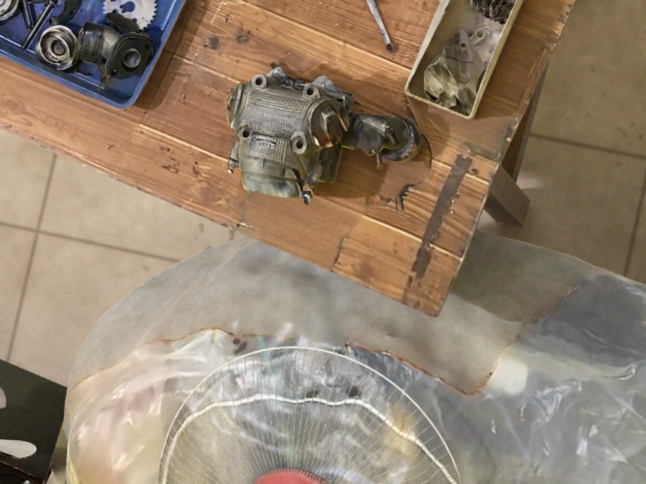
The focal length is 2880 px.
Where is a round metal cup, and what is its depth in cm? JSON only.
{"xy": [57, 39], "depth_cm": 369.0}
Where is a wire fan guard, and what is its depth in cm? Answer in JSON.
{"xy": [294, 475], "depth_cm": 367.0}
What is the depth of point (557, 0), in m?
3.62
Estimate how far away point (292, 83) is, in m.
3.59
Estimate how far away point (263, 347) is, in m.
3.76
